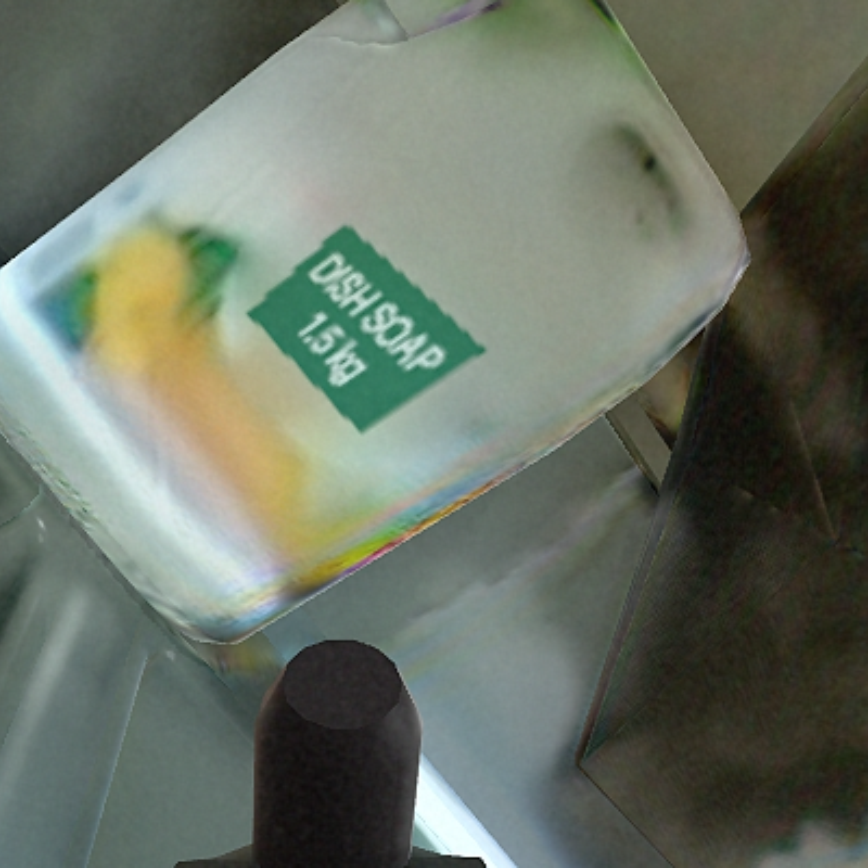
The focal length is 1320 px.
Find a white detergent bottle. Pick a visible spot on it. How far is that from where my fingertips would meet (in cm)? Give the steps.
Where the fingertips would meet: pixel (324, 857), depth ≈ 22.7 cm
White detergent bottle: pixel (458, 335), depth ≈ 39.8 cm
Ahead = object depth − fingertip depth = 39.8 − 22.7 = 17.1 cm
Right of the fingertips ≈ 3.7 cm
Down from the fingertips ≈ -10.3 cm
Total distance = √(ahead² + right² + down²) = √(17.1² + 3.7² + (-10.3)²) = 20.3 cm
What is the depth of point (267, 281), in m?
0.40
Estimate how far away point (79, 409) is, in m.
0.42
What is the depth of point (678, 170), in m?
0.39
